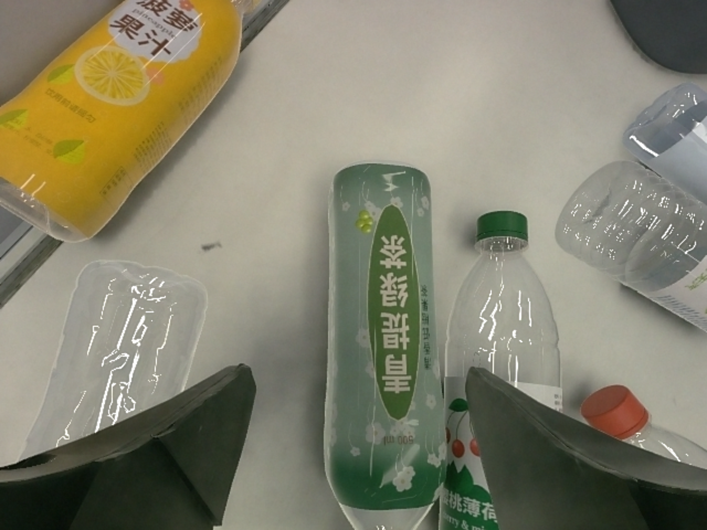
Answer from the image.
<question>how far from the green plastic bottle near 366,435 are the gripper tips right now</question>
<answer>I estimate 7.1 cm.</answer>
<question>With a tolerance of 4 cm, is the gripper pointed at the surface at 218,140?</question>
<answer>no</answer>
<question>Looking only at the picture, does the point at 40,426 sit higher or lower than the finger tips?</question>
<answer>In the picture, the point at 40,426 appears lower than the finger tips.</answer>
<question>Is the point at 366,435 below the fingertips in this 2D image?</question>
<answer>Yes.</answer>
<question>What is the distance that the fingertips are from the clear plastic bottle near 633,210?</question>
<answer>It's 20.4 cm.</answer>
